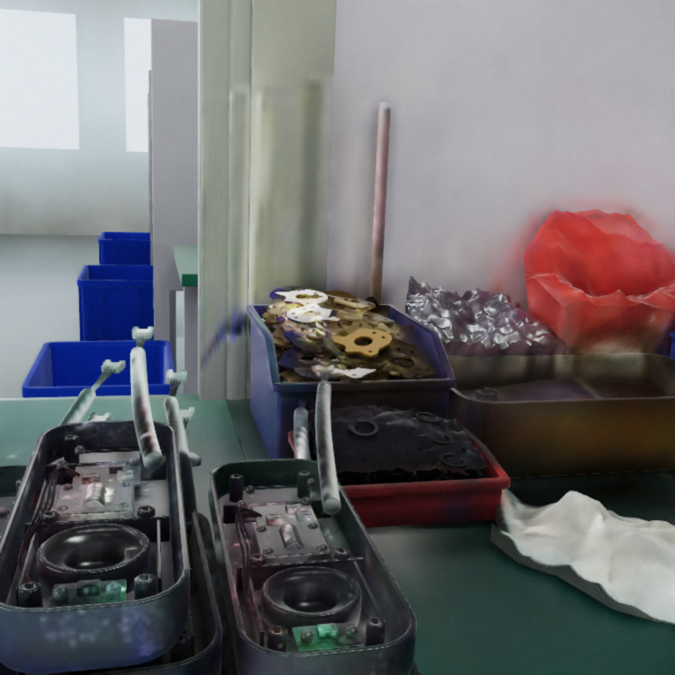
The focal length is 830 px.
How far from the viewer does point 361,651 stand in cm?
31.2

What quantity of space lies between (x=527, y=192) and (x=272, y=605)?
0.60 m

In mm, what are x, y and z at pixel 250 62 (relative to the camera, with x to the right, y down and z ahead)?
(-79, -249, 758)

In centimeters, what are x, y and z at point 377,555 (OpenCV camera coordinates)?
(1.9, 10.1, 38.8)

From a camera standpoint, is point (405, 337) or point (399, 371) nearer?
point (399, 371)

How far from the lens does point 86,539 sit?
1.147ft

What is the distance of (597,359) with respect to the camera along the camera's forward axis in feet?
2.63

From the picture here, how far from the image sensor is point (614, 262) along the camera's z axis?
874 mm

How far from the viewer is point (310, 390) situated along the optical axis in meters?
0.61

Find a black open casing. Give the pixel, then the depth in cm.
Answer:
(113, 568), 31.8 cm

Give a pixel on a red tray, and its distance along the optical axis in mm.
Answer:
[482, 503], 559 mm

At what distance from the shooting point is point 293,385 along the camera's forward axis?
1.997 ft

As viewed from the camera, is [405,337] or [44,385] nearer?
[405,337]

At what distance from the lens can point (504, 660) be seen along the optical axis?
0.41 meters

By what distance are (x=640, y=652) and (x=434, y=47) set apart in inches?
22.74

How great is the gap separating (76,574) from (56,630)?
0.04 metres

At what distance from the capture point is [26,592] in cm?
29.4

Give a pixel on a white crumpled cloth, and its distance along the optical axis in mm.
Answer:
(600,554), 490 mm

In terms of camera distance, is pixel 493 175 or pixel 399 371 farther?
pixel 493 175

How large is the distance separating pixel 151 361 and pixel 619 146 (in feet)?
4.75
